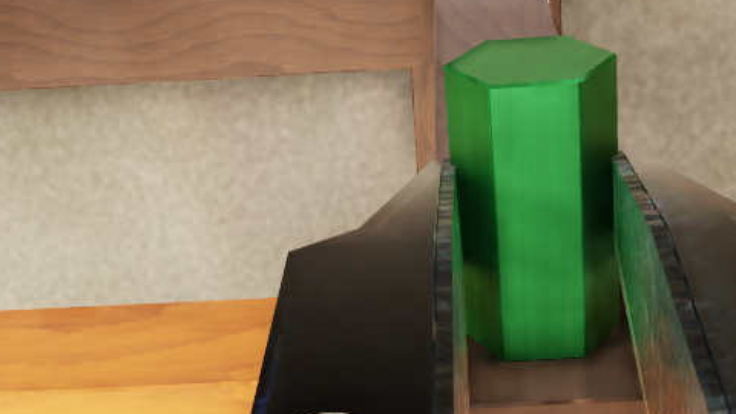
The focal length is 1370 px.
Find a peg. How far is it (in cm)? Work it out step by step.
Location: (551, 100)
Opposite edges: (528, 38), (549, 360)
Apparent size = √((549 - 528)² + (360 - 38)²) = 323 px
True size ≈ 3.1 cm
Distance = focal length × true size / apparent size = 1370 × 3.1 / 323 = 13.1 cm
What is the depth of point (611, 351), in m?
0.13
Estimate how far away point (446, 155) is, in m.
0.19
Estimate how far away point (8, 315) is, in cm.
14.6
